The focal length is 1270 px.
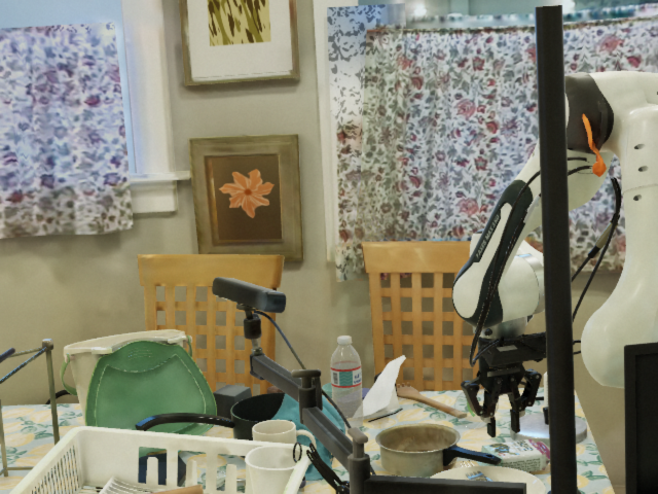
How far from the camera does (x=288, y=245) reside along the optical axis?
374.1cm

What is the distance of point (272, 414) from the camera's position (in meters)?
2.651

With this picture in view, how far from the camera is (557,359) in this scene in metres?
1.347

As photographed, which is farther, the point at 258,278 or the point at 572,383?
the point at 258,278

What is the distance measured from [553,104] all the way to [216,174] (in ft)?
8.142

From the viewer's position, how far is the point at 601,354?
60.77 inches

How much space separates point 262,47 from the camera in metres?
3.636

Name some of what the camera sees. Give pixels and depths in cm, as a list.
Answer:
- white dish rack [264,471]: 218.0 cm
- silver pot [422,442]: 251.4 cm
- wire stand [6,354]: 237.6 cm

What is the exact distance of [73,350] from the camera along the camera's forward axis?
259.2 cm

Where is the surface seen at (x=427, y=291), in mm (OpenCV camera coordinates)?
(274, 125, 3544)

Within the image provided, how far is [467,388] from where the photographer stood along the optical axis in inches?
82.44

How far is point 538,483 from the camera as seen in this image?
2.261 metres

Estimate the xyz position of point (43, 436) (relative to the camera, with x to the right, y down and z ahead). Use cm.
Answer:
(-61.4, 40.8, 272.8)

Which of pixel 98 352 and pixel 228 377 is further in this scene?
pixel 228 377

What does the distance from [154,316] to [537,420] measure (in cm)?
129.6

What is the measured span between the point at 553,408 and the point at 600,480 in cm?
103.4

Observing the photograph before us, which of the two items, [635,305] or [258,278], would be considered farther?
[258,278]

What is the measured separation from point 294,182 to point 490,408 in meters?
1.682
